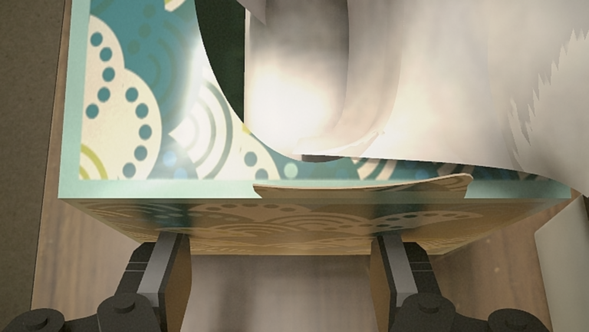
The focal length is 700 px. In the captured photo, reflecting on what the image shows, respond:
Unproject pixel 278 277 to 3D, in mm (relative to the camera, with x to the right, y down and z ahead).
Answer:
(-7, 48, 304)

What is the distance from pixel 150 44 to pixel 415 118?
61 millimetres

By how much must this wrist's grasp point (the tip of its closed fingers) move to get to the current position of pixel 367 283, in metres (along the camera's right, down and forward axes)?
(0.036, 0.024, 0.100)

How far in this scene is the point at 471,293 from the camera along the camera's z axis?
300 mm

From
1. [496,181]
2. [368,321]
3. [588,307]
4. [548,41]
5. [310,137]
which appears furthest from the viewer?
[368,321]

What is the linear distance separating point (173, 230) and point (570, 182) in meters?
0.108

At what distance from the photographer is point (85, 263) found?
307 millimetres

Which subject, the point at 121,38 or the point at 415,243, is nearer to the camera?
the point at 121,38

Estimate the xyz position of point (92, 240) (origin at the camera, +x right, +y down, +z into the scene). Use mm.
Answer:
(-90, 33, 310)

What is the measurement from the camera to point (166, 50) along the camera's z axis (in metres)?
0.155

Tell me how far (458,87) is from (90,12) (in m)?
0.084

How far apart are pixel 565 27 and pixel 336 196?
57 mm

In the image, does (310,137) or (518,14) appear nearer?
(518,14)

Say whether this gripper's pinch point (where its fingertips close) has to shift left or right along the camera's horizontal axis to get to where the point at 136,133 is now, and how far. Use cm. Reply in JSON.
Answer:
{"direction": "left", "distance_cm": 3.1}

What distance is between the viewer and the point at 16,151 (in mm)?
1272

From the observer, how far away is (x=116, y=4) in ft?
0.522

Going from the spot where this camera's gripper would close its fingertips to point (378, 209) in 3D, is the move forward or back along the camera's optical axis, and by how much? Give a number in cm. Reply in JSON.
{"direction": "back", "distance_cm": 4.1}

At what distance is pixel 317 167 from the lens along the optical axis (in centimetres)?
15.3

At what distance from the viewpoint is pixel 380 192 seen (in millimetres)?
146

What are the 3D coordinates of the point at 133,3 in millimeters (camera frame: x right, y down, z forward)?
(-36, -37, 158)

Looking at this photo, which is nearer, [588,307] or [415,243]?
[415,243]

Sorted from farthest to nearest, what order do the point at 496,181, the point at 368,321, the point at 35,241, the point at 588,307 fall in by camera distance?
the point at 35,241, the point at 368,321, the point at 588,307, the point at 496,181

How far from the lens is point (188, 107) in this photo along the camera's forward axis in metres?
0.153

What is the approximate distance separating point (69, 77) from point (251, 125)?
0.050 metres

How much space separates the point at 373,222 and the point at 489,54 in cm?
5.9

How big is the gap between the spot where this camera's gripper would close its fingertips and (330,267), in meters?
0.106

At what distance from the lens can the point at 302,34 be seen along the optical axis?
0.620ft
